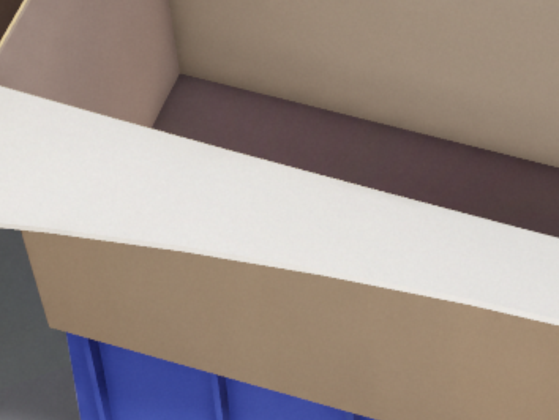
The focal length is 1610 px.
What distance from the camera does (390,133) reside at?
1498mm

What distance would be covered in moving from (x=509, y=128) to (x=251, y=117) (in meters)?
0.246

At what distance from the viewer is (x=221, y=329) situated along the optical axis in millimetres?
1266

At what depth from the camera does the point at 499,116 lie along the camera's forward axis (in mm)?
1437

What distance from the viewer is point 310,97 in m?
1.520

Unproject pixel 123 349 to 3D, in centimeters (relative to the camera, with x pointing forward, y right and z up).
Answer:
(139.8, -13.5, -12.1)

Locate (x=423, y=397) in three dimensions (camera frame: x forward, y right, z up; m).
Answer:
(1.233, 0.110, -0.143)

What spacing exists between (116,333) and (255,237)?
1.202ft

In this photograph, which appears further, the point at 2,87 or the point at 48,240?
the point at 48,240

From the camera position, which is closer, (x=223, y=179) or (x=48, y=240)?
(x=223, y=179)

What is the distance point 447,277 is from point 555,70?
45.0 centimetres

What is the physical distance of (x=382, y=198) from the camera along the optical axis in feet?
3.436

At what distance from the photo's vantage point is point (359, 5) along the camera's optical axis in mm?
1404

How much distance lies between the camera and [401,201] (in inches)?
41.19

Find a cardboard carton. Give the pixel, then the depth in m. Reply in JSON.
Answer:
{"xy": [296, 49], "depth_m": 1.478}

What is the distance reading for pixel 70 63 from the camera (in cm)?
128.7

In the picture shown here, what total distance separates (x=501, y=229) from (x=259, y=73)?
0.540 metres
